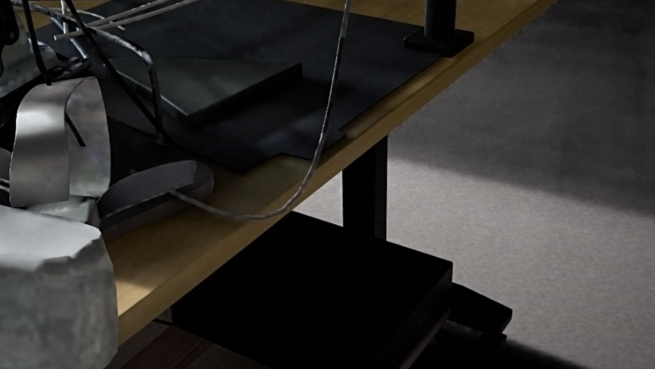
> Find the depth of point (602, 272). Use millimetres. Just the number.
1873
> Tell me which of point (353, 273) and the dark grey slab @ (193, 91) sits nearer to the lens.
dark grey slab @ (193, 91)
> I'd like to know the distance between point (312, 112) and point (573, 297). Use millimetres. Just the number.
1145
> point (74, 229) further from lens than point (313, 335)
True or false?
false
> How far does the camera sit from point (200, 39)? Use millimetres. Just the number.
1005
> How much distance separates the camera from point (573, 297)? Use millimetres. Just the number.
1799
